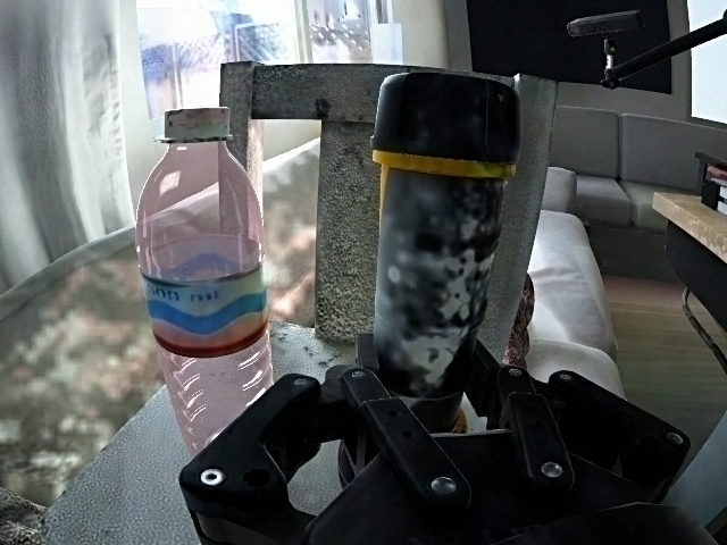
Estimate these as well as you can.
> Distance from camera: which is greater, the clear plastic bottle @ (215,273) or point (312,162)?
That's point (312,162).
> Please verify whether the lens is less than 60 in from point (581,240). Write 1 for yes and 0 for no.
1
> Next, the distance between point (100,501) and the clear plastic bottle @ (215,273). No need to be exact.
About 17 cm, straight-line.
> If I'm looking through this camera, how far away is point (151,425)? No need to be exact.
I'd say 22 cm.
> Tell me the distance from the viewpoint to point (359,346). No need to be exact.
That's 15 cm.
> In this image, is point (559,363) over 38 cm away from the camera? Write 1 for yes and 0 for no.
1
